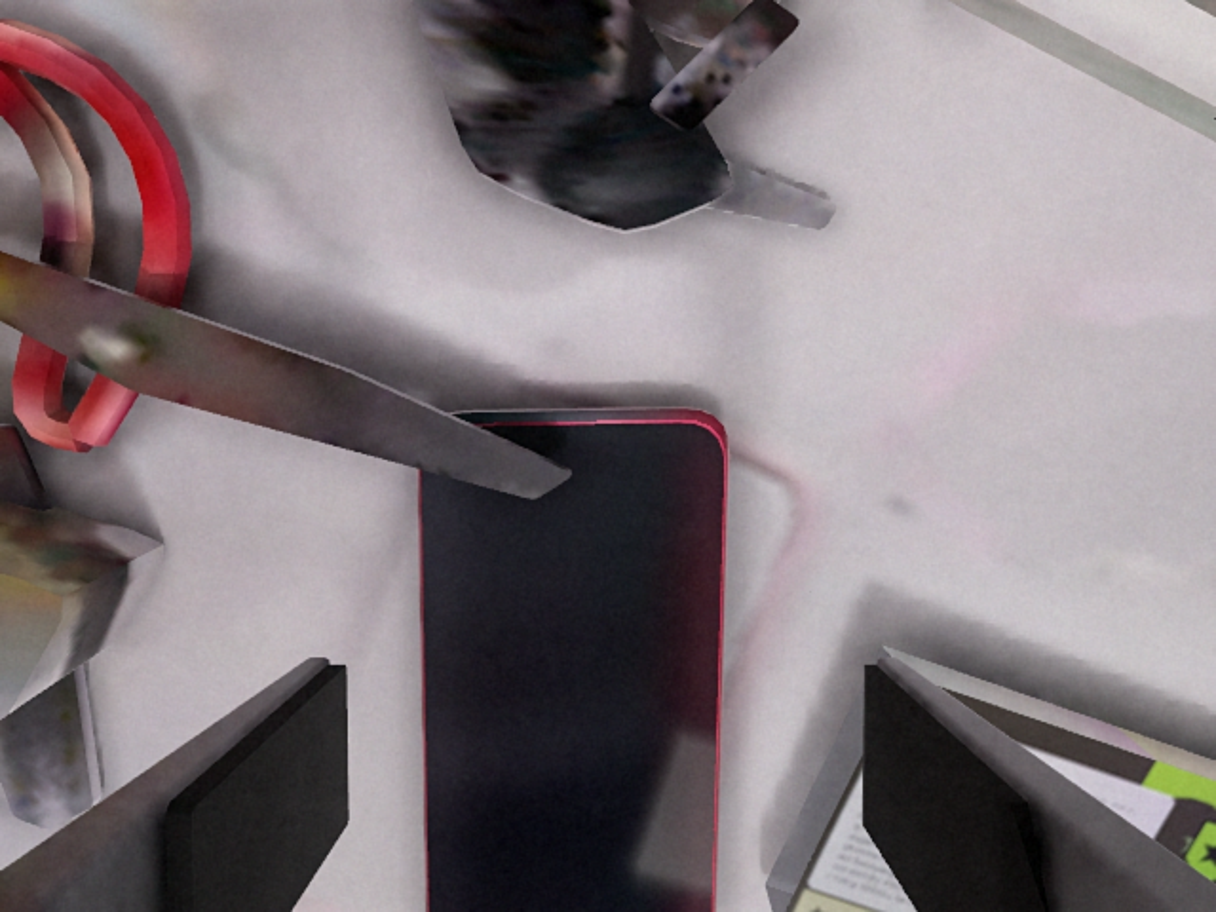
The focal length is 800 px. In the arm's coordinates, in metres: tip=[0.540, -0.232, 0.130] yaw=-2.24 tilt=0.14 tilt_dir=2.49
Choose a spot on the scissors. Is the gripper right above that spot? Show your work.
Scissors: at (111, 341)
Spot straight below the gripper: (604, 604)
Offset right in the picture ≈ -0.110 m
Offset up in the picture ≈ 0.067 m
Picture right, in the arm's axes = (cos(yaw), sin(yaw)) = (cos(-2.24), sin(-2.24)) = (-0.620, -0.784)
Picture up, in the arm's axes = (-sin(yaw), cos(yaw)) = (0.784, -0.620)
Move = offset right × picture right + offset up × picture up = -0.110 × (-0.620, -0.784) + 0.067 × (0.784, -0.620) = (0.121, 0.045) m
Target = tip + move = (0.540, -0.232) + (0.121, 0.045) = (0.661, -0.187) m
Length of the move = √(0.121² + 0.045²) = 0.129 m
Lined up (within 0.02 m)? 0.129 ≥ 0.02, so no
